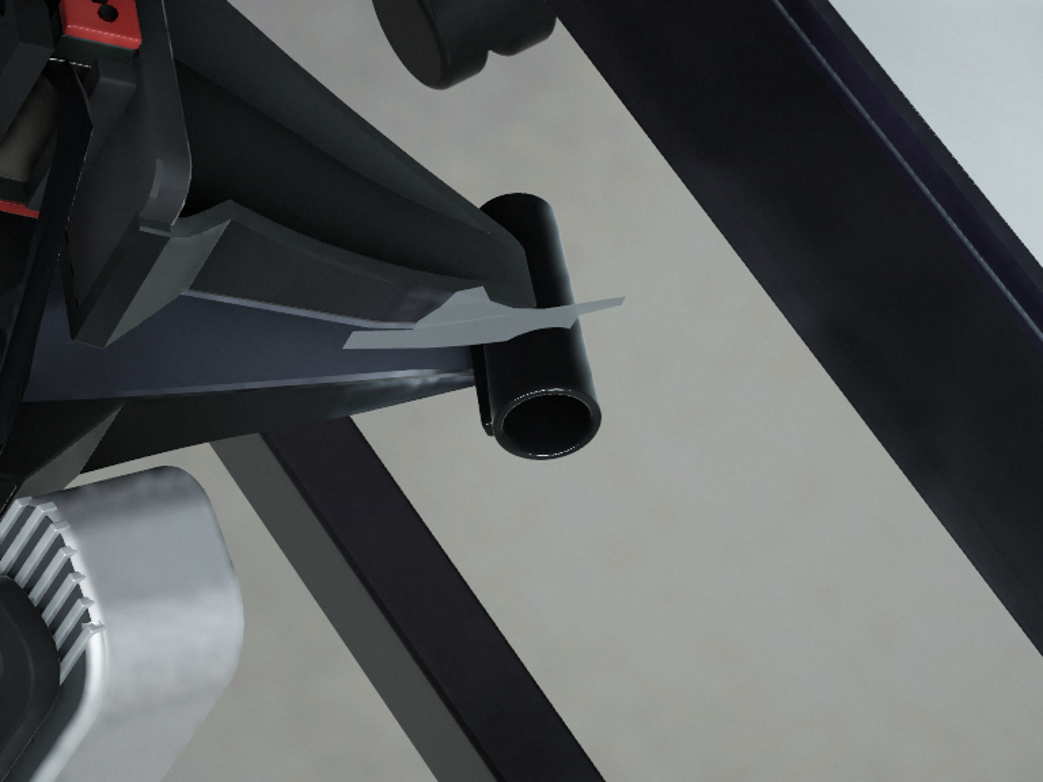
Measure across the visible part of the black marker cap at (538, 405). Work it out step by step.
Real size ≈ 1.7 cm
Endpoints: (522, 334), (551, 460)
Apparent size = sqrt((551 - 522)^2 + (460 - 334)^2) = 129 px
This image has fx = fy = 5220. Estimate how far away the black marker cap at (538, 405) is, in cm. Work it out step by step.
Depth = focal length * real size / apparent size = 5220 * 1.7 / 129 = 68.8 cm
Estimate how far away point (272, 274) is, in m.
0.65
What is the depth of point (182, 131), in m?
0.62
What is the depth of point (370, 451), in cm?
120.0
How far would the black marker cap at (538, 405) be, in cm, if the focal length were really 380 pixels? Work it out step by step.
Depth = focal length * real size / apparent size = 380 * 1.7 / 129 = 5.0 cm
